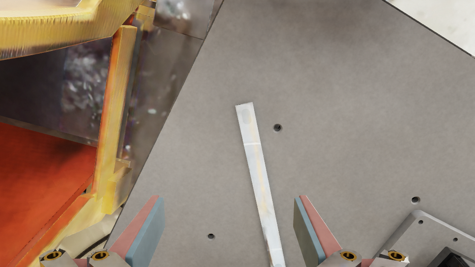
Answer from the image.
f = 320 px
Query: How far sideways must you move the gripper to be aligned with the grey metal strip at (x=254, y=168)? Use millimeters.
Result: 27 millimeters right.
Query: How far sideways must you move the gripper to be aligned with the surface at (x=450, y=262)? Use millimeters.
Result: 271 millimeters right.
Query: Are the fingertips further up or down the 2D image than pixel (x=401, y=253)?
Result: In the 2D image, the fingertips appear further up.
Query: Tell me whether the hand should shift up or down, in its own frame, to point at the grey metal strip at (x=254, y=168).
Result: Move down.
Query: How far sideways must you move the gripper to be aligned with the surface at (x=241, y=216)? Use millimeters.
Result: 11 millimeters right.
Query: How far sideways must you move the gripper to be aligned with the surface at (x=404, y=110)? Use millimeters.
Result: 211 millimeters right.
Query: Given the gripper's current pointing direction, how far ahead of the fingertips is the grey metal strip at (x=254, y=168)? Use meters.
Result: 0.211 meters or so.
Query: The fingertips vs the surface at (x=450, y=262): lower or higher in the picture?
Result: In the picture, the fingertips appear higher than the surface at (x=450, y=262).
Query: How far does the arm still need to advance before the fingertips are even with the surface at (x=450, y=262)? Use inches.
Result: 6.6 inches along the approach axis.
